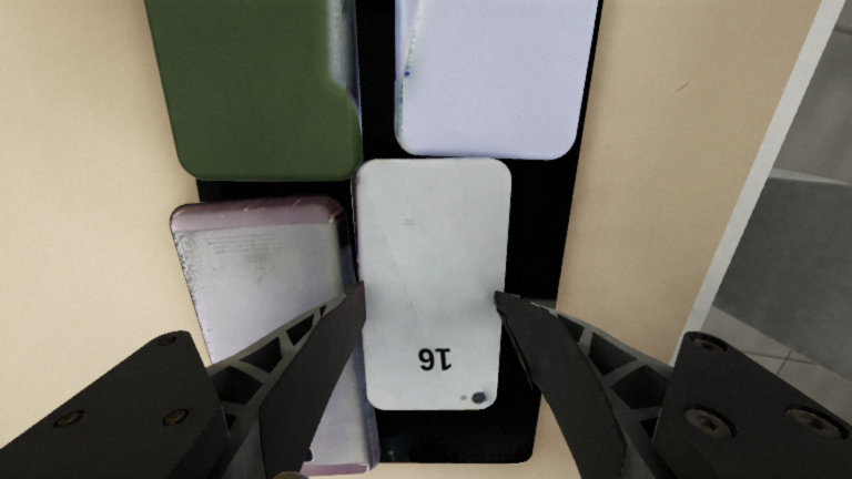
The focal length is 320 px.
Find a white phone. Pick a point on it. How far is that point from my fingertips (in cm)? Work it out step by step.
Where the fingertips would meet: pixel (432, 293), depth ≈ 13.3 cm
White phone: pixel (437, 342), depth ≈ 13.4 cm
Forward = object depth − fingertip depth = 13.4 − 13.3 = 0.1 cm
Right of the fingertips ≈ 0.2 cm
Down from the fingertips ≈ 2.1 cm
Straight-line distance = √(forward² + right² + down²) = √(0.1² + 0.2² + 2.1²) = 2.1 cm
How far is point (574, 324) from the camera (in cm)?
9.4
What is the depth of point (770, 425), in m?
0.045
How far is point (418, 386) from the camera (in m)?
0.141
